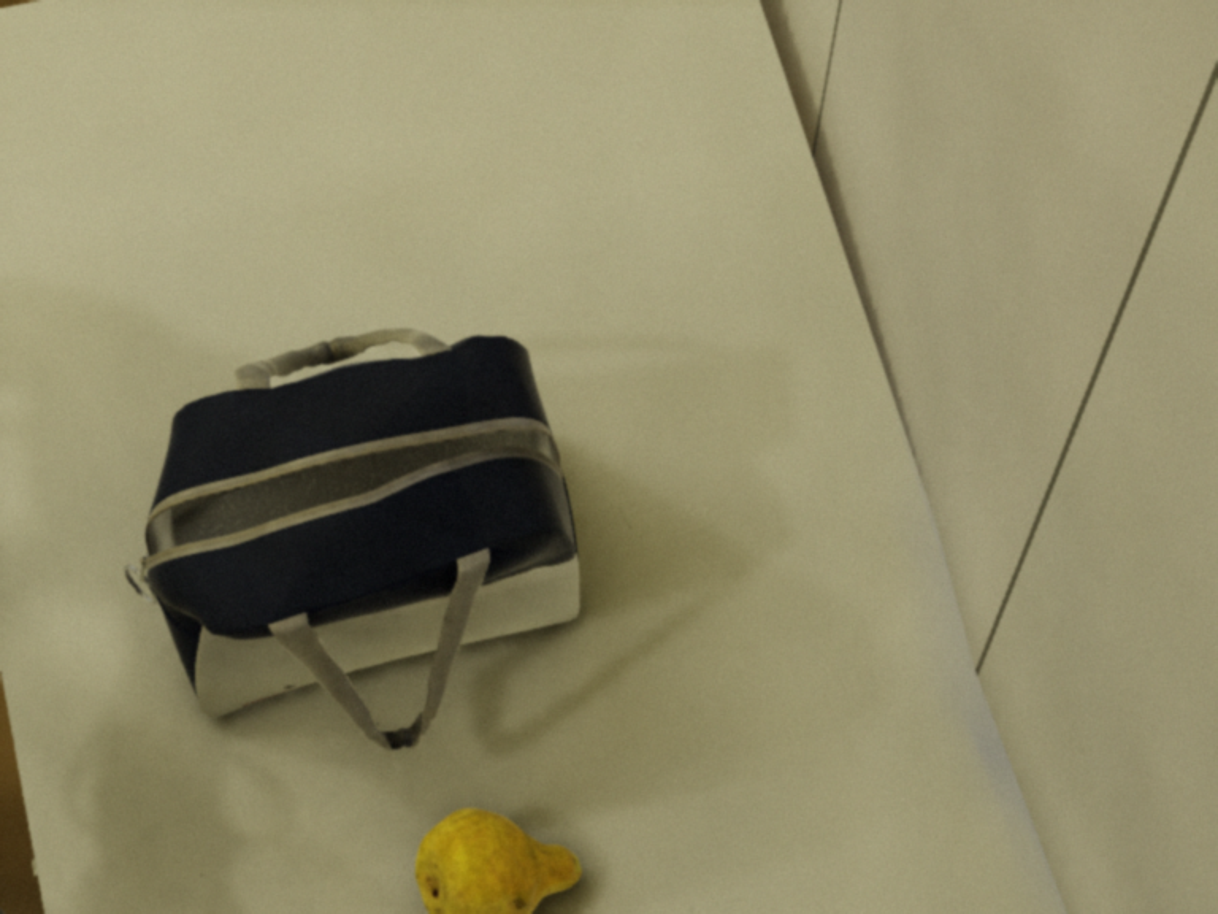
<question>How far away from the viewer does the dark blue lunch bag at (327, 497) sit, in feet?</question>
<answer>5.8</answer>
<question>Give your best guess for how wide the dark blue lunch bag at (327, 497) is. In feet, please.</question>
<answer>0.8</answer>
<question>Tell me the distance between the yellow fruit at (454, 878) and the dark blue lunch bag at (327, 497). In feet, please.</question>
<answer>0.9</answer>
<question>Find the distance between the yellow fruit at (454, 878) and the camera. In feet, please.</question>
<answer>5.3</answer>
